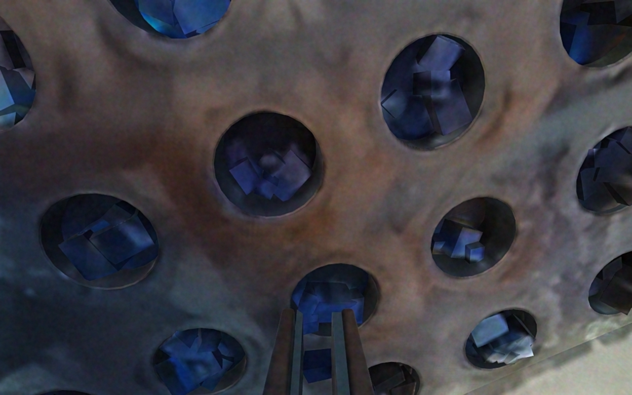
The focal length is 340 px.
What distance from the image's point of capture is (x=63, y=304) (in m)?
0.112

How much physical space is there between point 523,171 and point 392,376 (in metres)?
0.097

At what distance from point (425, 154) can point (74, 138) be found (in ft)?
0.340

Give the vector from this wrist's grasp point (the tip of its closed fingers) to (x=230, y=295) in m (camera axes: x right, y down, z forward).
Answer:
(-0.031, -0.012, 0.008)

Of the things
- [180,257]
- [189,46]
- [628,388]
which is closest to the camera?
[189,46]

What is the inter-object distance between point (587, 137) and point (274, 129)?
0.354ft

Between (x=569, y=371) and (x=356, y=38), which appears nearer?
(x=356, y=38)

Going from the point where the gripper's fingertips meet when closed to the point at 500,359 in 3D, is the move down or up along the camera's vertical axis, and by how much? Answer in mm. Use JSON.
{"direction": "down", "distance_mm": 26}

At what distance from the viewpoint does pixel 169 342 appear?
12.2 cm

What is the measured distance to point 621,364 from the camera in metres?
0.148

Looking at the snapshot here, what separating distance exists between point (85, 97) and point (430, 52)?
0.098m

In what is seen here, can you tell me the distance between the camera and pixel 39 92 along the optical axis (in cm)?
8.9

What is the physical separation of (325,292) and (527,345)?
93 millimetres

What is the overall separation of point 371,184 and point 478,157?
0.038 m

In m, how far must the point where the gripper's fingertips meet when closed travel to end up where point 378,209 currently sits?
0.047

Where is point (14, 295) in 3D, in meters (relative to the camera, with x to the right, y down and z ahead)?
(-0.096, 0.031, 0.108)

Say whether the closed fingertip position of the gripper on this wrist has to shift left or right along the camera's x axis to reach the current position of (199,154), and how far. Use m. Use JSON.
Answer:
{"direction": "left", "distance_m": 0.035}

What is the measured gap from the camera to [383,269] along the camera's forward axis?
0.411 ft

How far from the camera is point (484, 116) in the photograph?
109 millimetres

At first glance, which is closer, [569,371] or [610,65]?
[610,65]

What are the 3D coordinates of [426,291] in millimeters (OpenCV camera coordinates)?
(43, 36, 132)

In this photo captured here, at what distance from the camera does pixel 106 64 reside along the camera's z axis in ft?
0.290

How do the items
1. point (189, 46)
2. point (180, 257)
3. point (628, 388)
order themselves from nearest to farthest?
point (189, 46) → point (180, 257) → point (628, 388)

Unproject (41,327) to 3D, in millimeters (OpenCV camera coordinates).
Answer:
(-92, 43, 114)

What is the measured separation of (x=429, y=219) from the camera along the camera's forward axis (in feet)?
0.394

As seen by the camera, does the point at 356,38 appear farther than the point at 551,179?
No

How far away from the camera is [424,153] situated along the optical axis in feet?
0.363
